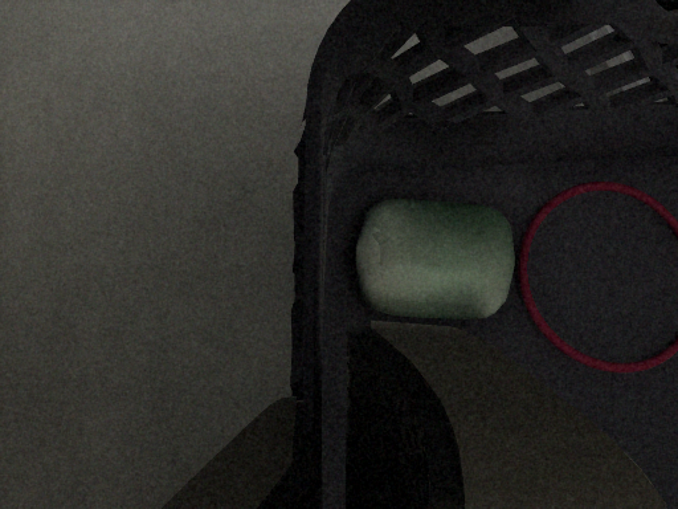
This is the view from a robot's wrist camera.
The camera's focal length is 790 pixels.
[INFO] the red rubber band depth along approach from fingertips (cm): 7.6
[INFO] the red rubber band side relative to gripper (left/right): right
